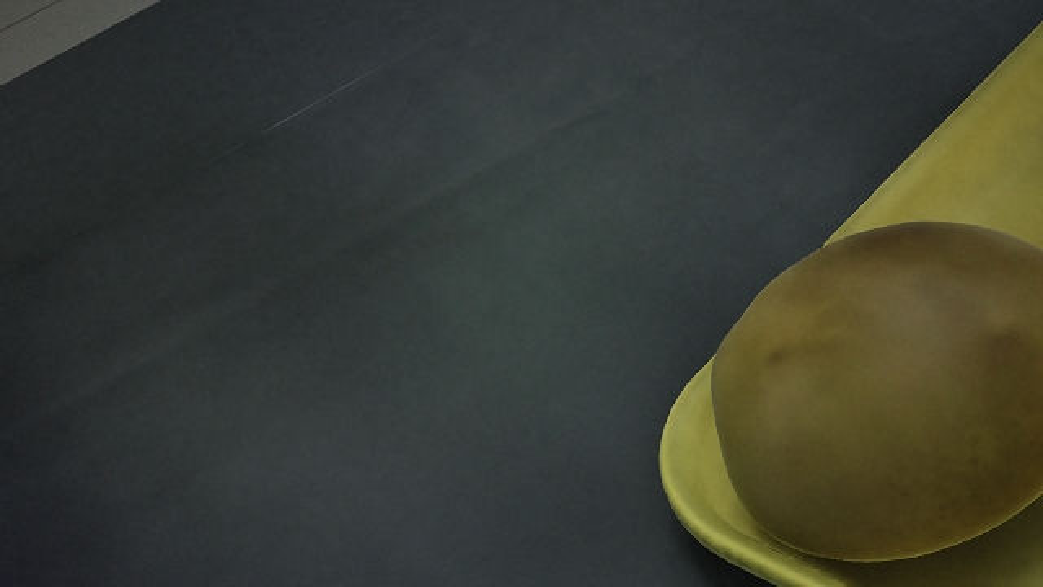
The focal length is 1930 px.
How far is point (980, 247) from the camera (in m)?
0.33
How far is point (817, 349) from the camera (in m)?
0.32
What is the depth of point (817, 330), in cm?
32.5
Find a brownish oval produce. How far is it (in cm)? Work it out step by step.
Location: (908, 393)
Edges: (876, 228), (876, 560)
Apparent size = 560 - 228 = 332 px
True size ≈ 5.7 cm
Distance from the camera = focal length * true size / apparent size = 1930 * 5.7 / 332 = 33.1 cm
